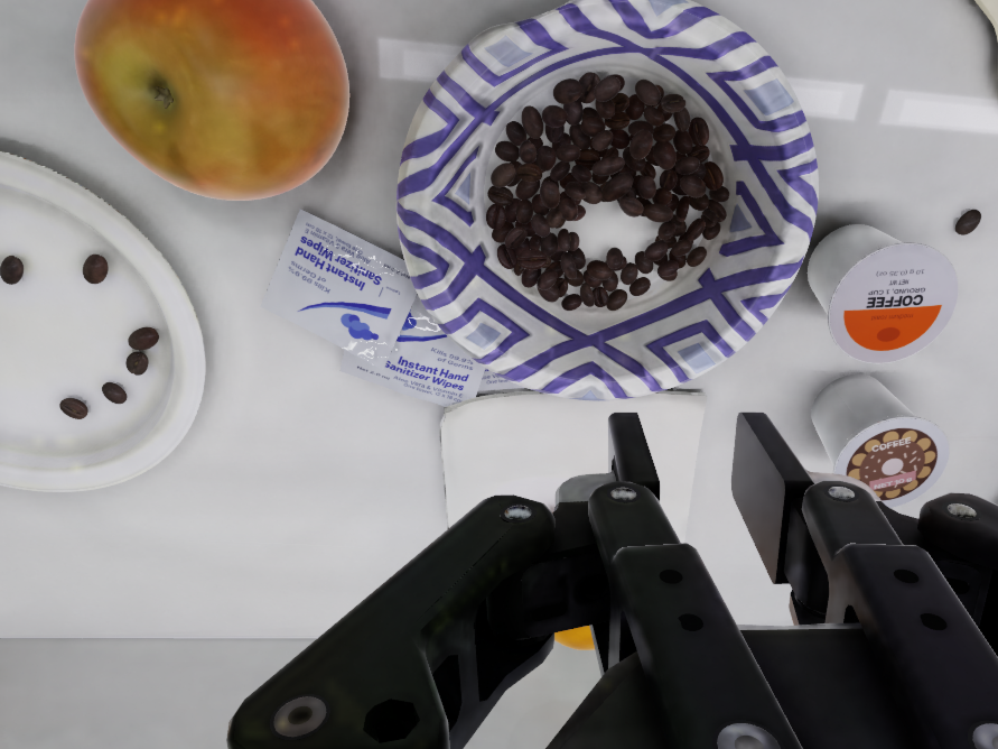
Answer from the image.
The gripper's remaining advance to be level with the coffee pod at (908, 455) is 120 millimeters.
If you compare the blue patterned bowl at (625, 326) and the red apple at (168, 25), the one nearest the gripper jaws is the blue patterned bowl.
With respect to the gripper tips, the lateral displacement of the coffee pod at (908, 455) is 120 millimeters right.
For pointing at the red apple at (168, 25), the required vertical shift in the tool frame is up.
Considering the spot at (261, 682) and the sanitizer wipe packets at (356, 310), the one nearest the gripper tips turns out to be the sanitizer wipe packets at (356, 310).
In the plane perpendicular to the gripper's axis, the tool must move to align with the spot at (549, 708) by 36 millimeters left and 217 millimeters down.
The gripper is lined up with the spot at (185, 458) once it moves 205 millimeters left and 74 millimeters down.
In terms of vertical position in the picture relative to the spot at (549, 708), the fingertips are further up.
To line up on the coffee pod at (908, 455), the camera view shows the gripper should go down.
